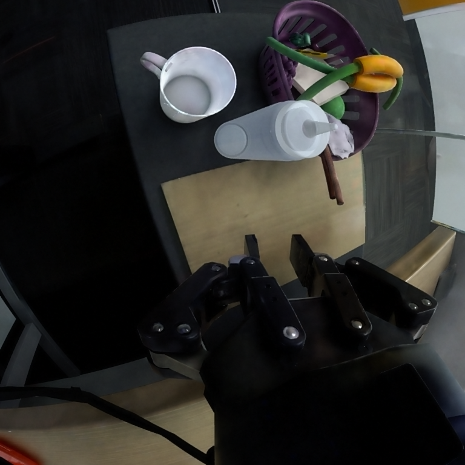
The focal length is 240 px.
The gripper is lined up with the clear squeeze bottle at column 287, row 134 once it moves 0.9 cm to the right and 8.0 cm up.
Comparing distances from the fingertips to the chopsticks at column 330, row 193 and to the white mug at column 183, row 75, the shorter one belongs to the chopsticks.
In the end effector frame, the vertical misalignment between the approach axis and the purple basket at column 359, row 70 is 15.1 cm up.
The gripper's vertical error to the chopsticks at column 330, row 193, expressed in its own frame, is 2.6 cm up.
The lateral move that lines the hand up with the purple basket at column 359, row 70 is 8.8 cm to the right.
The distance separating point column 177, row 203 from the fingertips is 17.0 cm.
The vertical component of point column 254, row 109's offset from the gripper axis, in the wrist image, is 11.8 cm up.
